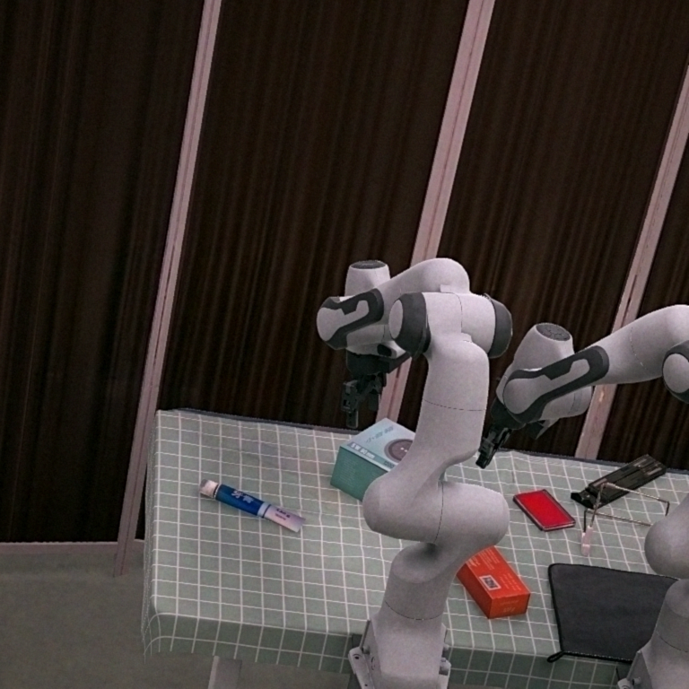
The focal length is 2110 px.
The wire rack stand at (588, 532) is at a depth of 4.24 m.
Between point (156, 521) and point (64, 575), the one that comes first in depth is point (156, 521).
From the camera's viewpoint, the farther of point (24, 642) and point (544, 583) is point (24, 642).
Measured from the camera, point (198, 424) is 4.40 m away.
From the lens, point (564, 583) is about 4.13 m away.
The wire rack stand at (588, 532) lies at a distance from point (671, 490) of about 0.35 m.
